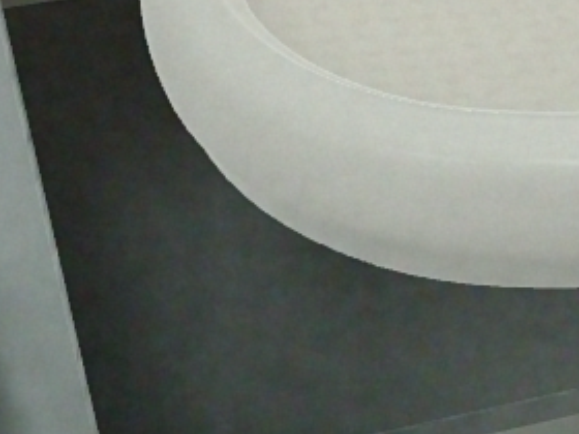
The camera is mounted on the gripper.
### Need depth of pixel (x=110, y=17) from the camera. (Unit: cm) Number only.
55.3

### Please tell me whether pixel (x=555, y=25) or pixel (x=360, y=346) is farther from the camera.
pixel (x=360, y=346)

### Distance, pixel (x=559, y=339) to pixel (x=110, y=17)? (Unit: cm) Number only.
22.4

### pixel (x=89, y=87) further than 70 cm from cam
no

